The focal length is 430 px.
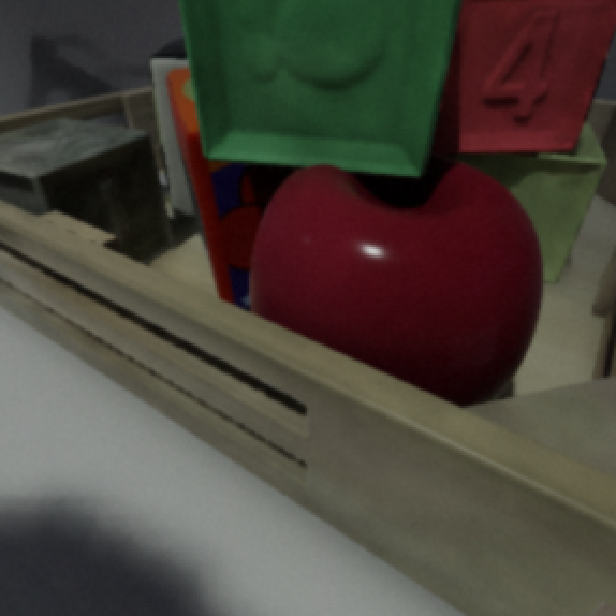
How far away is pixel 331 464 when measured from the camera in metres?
0.089

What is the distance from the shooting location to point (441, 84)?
0.085 m

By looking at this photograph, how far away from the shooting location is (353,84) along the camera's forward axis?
3.59 inches

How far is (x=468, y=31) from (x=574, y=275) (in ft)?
0.375

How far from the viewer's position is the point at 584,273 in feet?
0.621

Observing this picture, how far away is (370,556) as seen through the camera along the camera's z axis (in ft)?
0.330

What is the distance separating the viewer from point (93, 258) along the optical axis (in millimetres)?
111

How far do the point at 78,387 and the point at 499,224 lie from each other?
138 millimetres

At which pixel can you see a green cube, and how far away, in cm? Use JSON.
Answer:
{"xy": [308, 22], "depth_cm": 8.5}

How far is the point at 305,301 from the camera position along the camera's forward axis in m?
0.086

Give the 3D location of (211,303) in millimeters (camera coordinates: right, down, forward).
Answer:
(-20, -1, 95)

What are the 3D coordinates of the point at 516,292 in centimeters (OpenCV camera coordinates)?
(4.2, -0.3, 8.3)

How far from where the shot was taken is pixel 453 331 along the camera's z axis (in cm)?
8.0
